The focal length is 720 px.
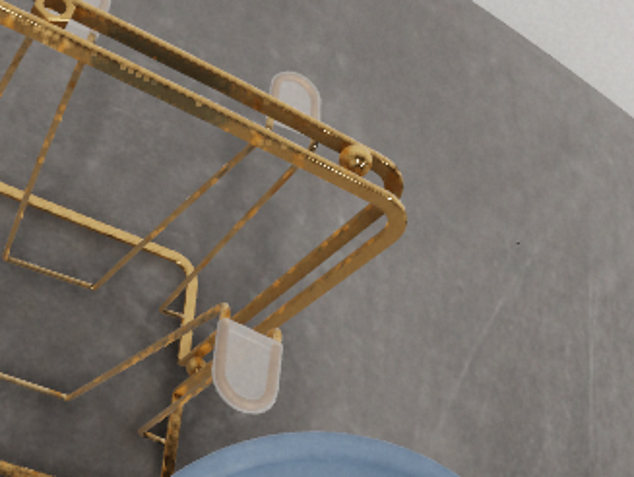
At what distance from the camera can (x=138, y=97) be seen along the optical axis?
391 millimetres

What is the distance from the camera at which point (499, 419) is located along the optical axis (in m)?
0.438

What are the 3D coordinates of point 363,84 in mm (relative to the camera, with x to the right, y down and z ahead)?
(33, -112, 513)

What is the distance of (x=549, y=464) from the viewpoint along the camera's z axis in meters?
0.447

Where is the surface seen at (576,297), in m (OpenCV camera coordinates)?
(0.210, 0.047, 0.551)

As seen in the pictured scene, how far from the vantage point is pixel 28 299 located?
30.4 centimetres

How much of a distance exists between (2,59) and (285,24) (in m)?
0.213

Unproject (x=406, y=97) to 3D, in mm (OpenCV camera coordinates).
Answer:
(67, -107, 536)

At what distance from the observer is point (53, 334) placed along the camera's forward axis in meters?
0.304

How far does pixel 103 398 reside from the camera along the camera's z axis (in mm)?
304

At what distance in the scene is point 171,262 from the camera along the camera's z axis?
35.6 centimetres

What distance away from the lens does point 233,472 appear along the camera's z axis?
0.082 metres

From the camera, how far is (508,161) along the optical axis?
58.0 cm

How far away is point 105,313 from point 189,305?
1.67 inches
